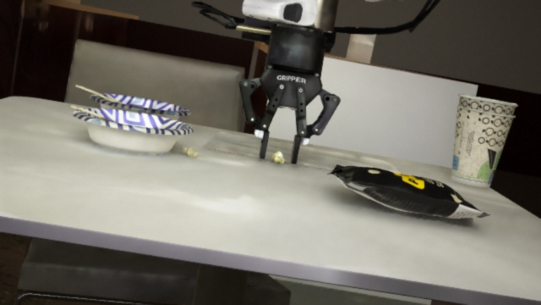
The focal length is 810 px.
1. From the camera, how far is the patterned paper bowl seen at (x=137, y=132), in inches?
About 37.7 inches from the camera.
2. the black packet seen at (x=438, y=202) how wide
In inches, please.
Just about 1.6 inches.
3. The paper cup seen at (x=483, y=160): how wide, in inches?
Probably around 2.8 inches.
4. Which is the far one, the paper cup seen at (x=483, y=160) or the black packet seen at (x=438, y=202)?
I think the paper cup.
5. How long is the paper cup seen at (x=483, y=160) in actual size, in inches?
I'd put the paper cup seen at (x=483, y=160) at 4.4 inches.
